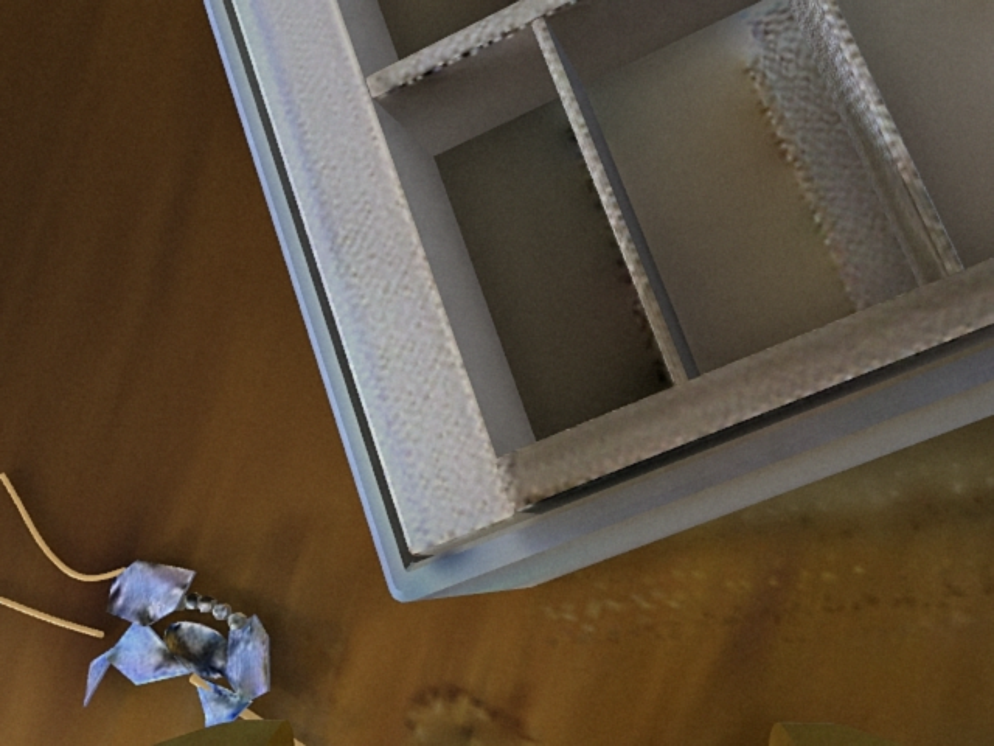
### Alignment to point (356, 221), two components please: lateral and vertical. A rough figure will do.
2 cm left and 3 cm up.

### If we only count the gripper's forward direction, how far is point (356, 221) from the fingertips? A rough figure will do.
~6 cm.

### quick one: wrist camera frame, up or down for the fingers to point at point (345, 348)
Up.

### In this picture, the blue earring at (159, 664) is left of the gripper or right?
Left.

### How should I move, left or right, to get my gripper in line with point (345, 348)?
Left.

### How far ahead of the fingertips, in the direction they point, is the blue earring at (159, 664)? A rough figure will do.
~8 cm.

